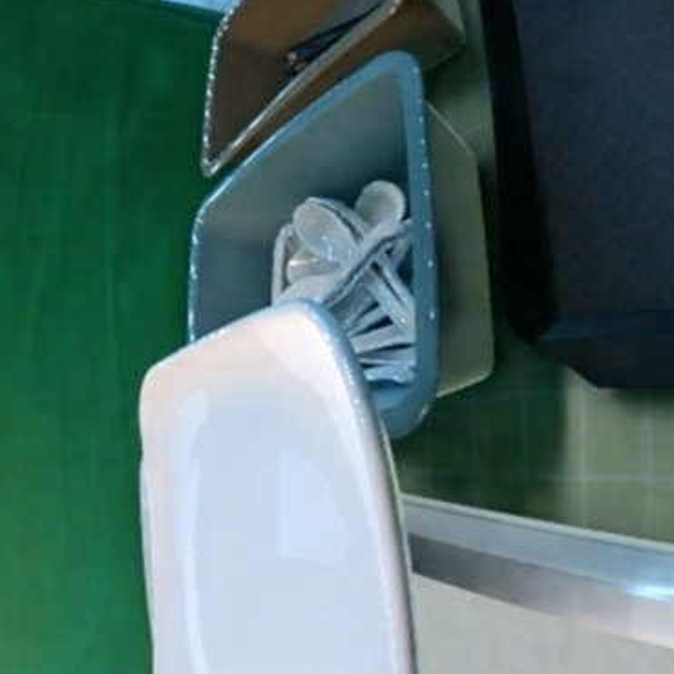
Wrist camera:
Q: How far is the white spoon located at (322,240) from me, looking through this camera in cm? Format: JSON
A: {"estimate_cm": 43.3}
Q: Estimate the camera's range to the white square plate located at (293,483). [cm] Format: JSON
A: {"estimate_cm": 14.7}
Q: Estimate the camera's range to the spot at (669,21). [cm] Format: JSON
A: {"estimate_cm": 22.4}
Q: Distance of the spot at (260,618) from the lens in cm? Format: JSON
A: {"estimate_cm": 16.1}
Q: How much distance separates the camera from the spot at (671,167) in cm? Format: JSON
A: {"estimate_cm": 22.7}
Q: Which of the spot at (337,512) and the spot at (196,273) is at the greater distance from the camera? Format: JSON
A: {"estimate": "spot at (196,273)"}
